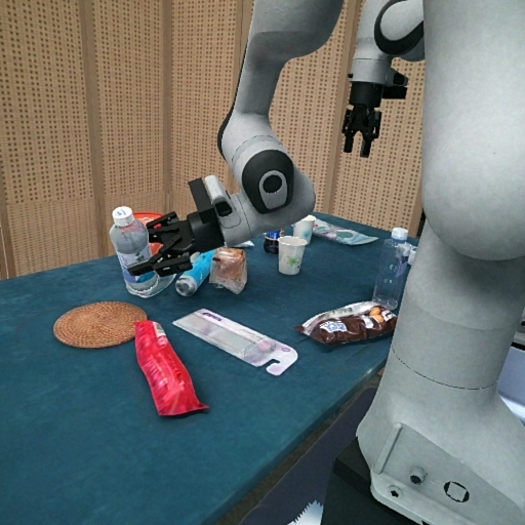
> The white paper cup located at 291,256 — how wide is it in reality?
Looks like 6.0 cm.
> what length is the brown snack bag located at 332,333
About 18.4 cm, I think.
